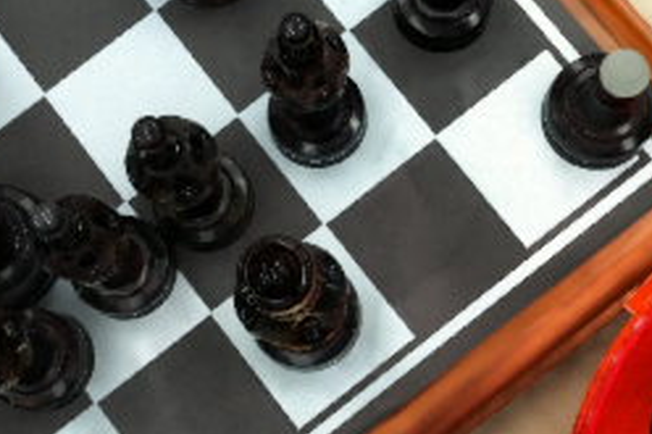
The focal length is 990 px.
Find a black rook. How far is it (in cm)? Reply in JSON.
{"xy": [319, 309], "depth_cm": 21.4}
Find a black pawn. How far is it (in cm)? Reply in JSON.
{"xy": [308, 48], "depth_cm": 21.7}
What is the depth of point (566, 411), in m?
0.28
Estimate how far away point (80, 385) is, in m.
0.27
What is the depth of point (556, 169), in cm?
27.3
